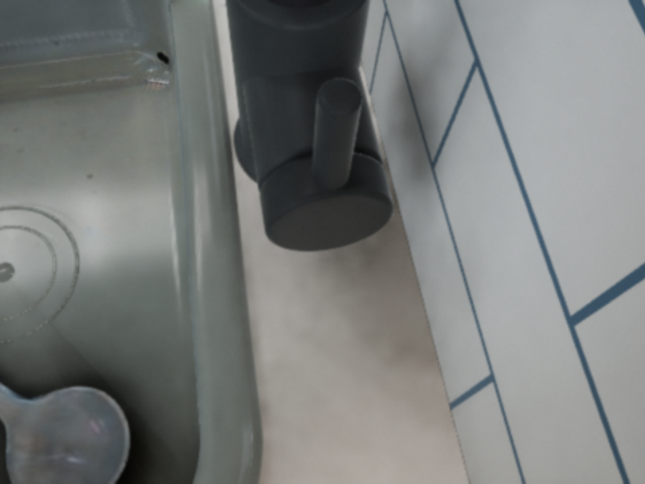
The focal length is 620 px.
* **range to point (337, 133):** 4 inches
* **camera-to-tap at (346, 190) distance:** 5 inches
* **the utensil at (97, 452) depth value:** 8 inches
